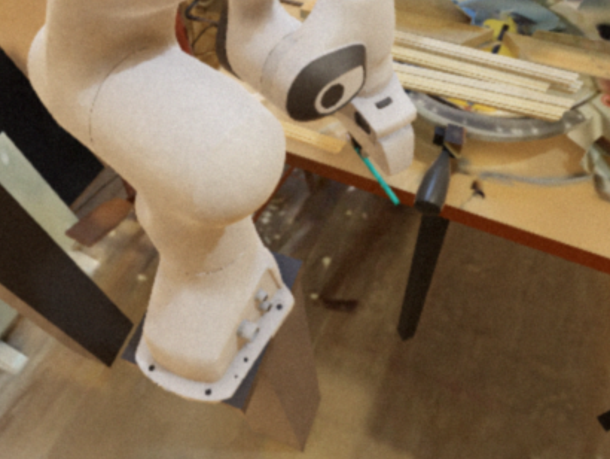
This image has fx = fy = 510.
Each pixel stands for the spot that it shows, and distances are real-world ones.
> How far would I have to move to get from the spot at (476,52) to the spot at (601,112) in a straight line?
About 186 mm.
> How far is the spot at (601,112) from me, looking through this camera?
About 715 mm.
> Estimate depth: the spot at (159,152).
About 331 mm.
> Given 1600 mm, is the spot at (601,143) nearer the camera than that? (yes/no)
Yes.
> What's the camera's distance to the spot at (270,416)?
About 1062 mm.
> Give the depth of the spot at (476,52) relative to the camera.
About 760 mm.
> Which has the larger depth value, the spot at (298,43) or the spot at (277,418)?
The spot at (277,418).
